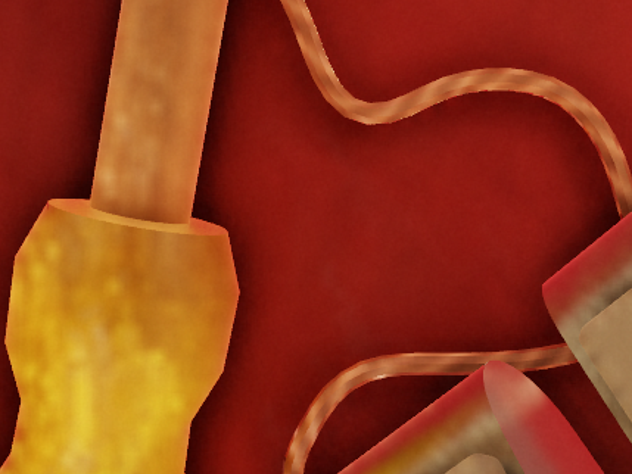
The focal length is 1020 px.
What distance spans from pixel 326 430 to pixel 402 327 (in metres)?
0.013

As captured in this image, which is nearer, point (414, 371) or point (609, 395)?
point (609, 395)

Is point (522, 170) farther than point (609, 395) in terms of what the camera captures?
Yes

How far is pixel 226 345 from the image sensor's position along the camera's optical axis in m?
0.087

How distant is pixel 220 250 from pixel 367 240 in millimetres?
18

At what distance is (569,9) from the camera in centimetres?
9.4

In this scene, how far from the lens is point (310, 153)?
9.6 centimetres

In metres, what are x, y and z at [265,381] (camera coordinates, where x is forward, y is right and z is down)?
(0.099, -0.005, 0.014)

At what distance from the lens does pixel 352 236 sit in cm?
9.7

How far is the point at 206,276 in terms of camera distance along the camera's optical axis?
0.083 metres

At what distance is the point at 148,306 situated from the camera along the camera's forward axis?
0.261 ft

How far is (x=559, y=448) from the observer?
0.257 ft

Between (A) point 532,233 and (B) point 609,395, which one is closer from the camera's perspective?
(B) point 609,395

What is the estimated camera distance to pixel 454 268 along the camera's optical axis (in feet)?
0.319

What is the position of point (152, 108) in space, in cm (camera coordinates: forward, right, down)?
(8.2, -1.3, -1.0)

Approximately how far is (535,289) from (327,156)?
24mm
